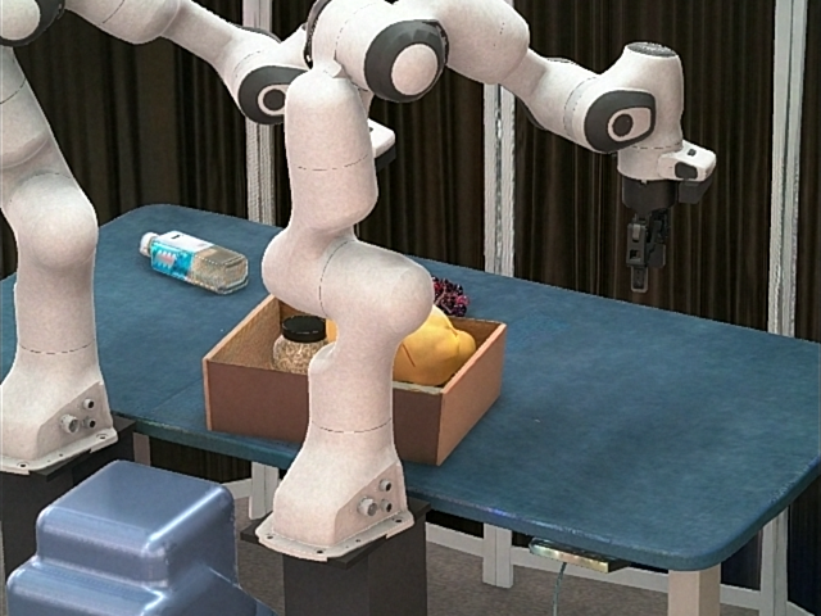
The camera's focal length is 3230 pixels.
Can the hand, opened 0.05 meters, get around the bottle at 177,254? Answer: nope
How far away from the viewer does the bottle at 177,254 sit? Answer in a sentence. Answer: The bottle at 177,254 sits 5.09 meters from the camera.
